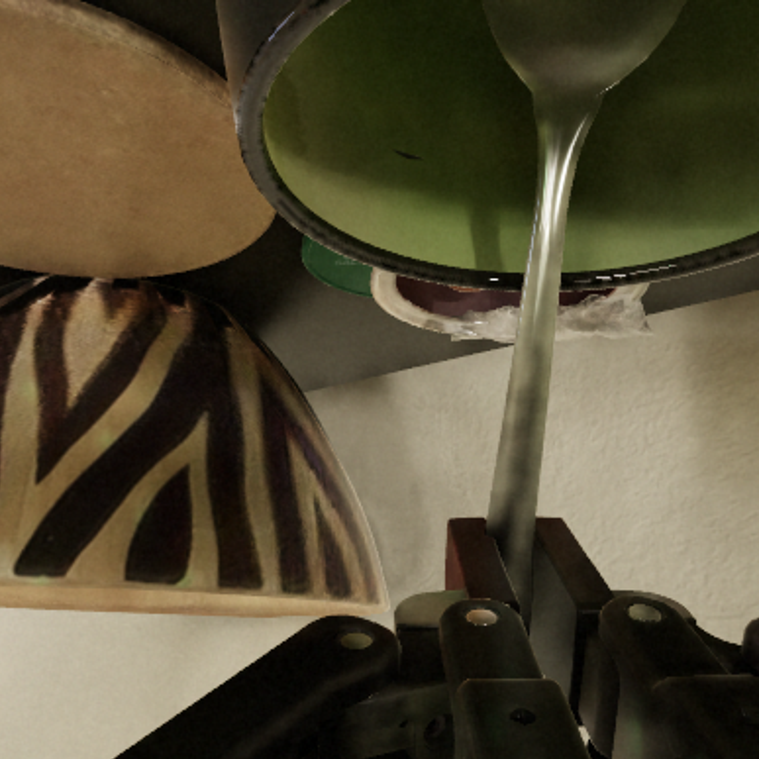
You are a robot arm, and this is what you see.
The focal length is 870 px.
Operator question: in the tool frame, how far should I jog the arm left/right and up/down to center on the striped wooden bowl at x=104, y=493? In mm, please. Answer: left by 117, down by 42
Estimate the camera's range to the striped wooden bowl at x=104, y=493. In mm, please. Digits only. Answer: 327
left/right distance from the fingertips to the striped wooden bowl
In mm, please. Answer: left by 117
